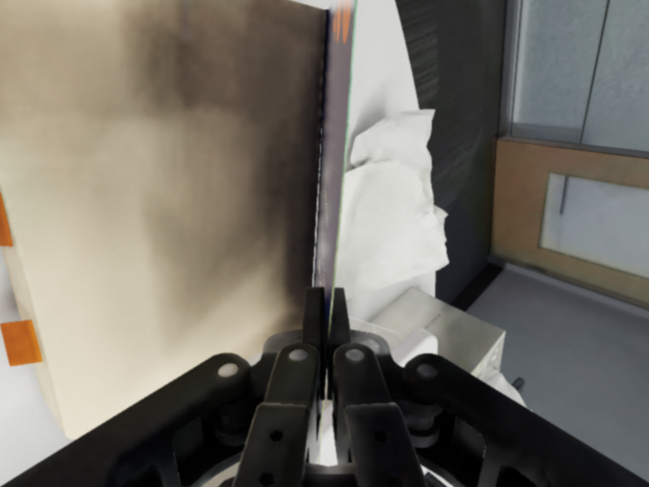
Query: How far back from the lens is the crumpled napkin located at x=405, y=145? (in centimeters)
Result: Close to 34 cm.
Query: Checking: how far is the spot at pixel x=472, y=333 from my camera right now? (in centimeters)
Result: The spot at pixel x=472, y=333 sits about 43 cm away.
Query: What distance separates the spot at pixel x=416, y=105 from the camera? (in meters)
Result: Looks like 0.40 m.
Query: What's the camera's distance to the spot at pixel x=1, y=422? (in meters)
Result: 0.22 m.
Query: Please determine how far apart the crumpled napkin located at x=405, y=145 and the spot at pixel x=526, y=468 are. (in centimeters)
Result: roughly 30 cm
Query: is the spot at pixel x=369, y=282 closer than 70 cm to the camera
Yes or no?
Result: Yes.
